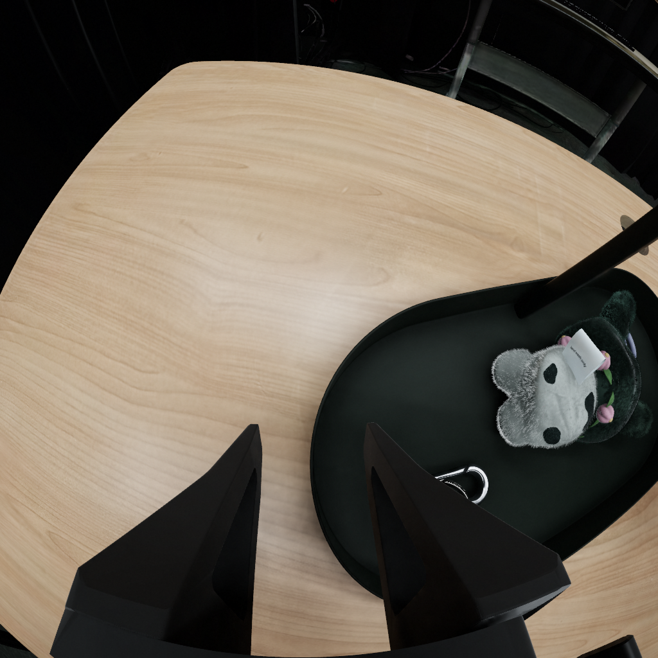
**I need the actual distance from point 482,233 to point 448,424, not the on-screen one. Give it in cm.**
About 13.1 cm, straight-line.

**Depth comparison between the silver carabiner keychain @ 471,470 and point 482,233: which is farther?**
Looks like point 482,233.

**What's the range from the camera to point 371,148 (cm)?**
I'd say 22.1 cm.

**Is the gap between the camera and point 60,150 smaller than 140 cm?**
yes

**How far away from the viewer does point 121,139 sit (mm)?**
I'd say 222 mm.

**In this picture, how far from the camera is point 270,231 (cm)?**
Looks like 19.1 cm.

